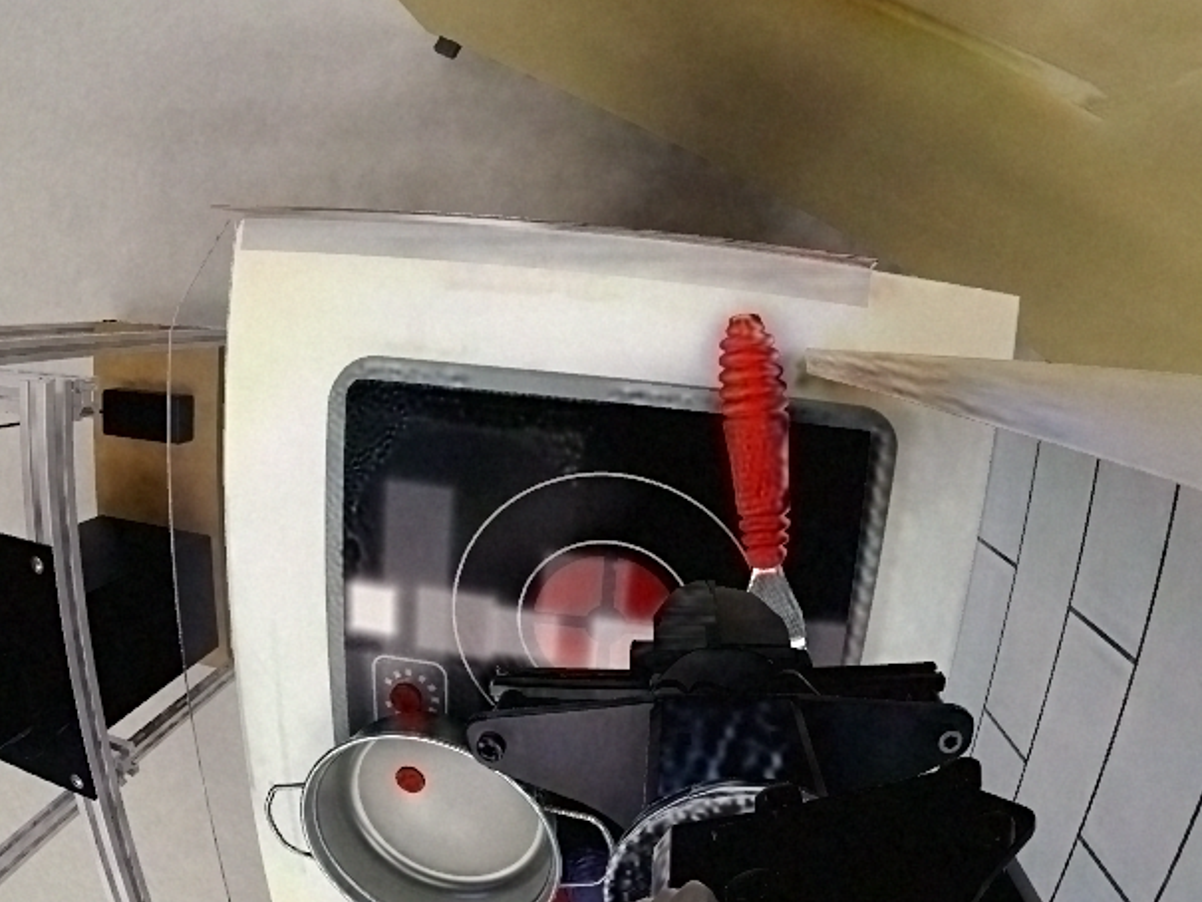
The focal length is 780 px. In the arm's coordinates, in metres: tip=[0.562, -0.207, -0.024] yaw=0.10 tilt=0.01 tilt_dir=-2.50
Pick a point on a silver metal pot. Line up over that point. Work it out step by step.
Silver metal pot: pixel (489, 839)
Where the gripper would land: (705, 564)
Offset right in the picture ~ -0.084 m
Offset up in the picture ~ -0.118 m
Picture right, in the arm's axes = (cos(yaw), sin(yaw)) = (cos(0.10), sin(0.10)) = (0.995, 0.100)
Picture up, in the arm's axes = (-sin(yaw), cos(yaw)) = (-0.100, 0.995)
Move = offset right * picture right + offset up * picture up = -0.084 * (0.995, 0.100) + (-0.118) * (-0.100, 0.995) = (-0.072, -0.126) m
Goal = tip + move = (0.562, -0.207) + (-0.072, -0.126) = (0.490, -0.333) m
Distance to move = sqrt((-0.072)**2 + (-0.126)**2) = 0.145 m
Already lined up (within 0.02 m)? 0.145 >= 0.02, so no
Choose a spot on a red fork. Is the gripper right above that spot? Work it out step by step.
Red fork: pixel (753, 388)
Where the gripper would land: (705, 564)
Offset right in the picture ~ 0.014 m
Offset up in the picture ~ 0.060 m
Picture right, in the arm's axes = (cos(yaw), sin(yaw)) = (cos(0.10), sin(0.10)) = (0.995, 0.100)
Picture up, in the arm's axes = (-sin(yaw), cos(yaw)) = (-0.100, 0.995)
Move = offset right * picture right + offset up * picture up = 0.014 * (0.995, 0.100) + 0.060 * (-0.100, 0.995) = (0.008, 0.061) m
Goal = tip + move = (0.562, -0.207) + (0.008, 0.061) = (0.570, -0.146) m
Distance to move = sqrt(0.008**2 + 0.061**2) = 0.062 m
Lined up (within 0.02 m)? 0.062 >= 0.02, so no
